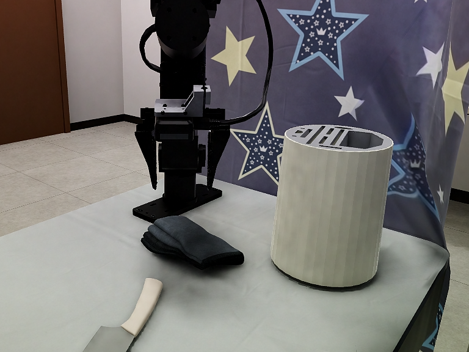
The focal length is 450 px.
Input: For this image, determine the depth of the grey bladed knife at x=122, y=342. Give it in millimetres. Leave out the unit.
Output: 501
Input: Before I pick it up, is the white round knife rack at x=332, y=228 wider than 300 mm?
Output: Nope.
Input: Length of the white round knife rack at x=332, y=228 (longest side)? Give it in millimetres. Leave out the unit.
Output: 235
